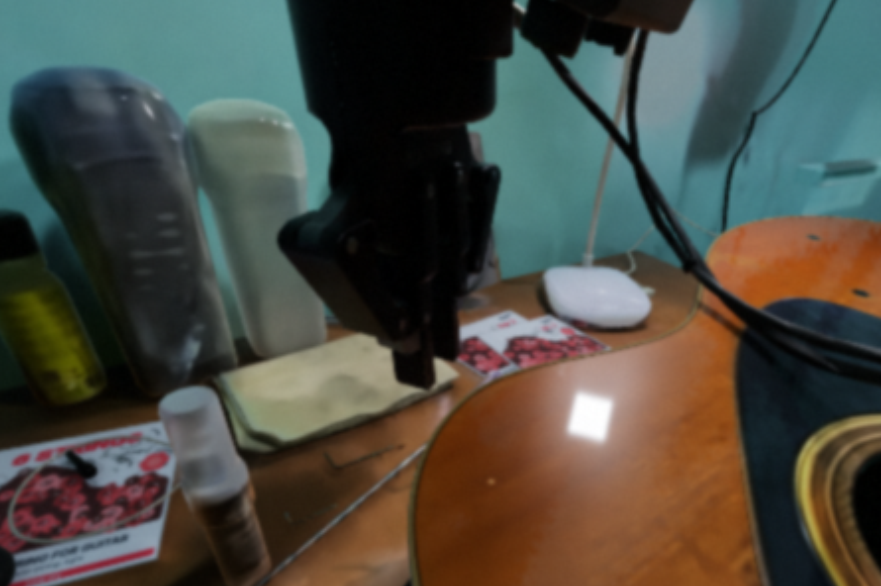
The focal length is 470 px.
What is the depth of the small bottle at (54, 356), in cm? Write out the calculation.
Real span ~ 8.3 cm
Edge pixels: (15, 277), (76, 401)
Span in pixels = sqrt((76 - 15)**2 + (401 - 277)**2) = 138 px
Depth = focal length * real span / span in pixels = 470 * 8.3 / 138 = 28.3 cm
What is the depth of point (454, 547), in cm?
11.3
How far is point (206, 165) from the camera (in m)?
0.289
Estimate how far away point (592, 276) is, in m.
0.488
